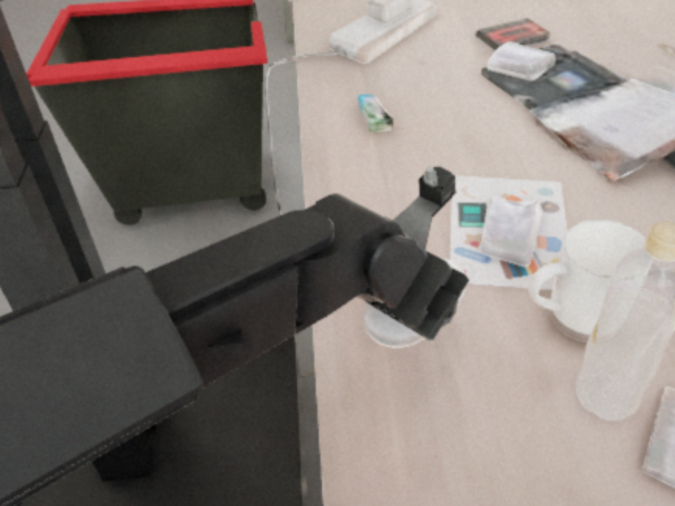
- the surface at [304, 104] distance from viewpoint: 1.127 m
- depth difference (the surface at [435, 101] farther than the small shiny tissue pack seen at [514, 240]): 0.284 m
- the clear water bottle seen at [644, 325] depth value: 0.565 m
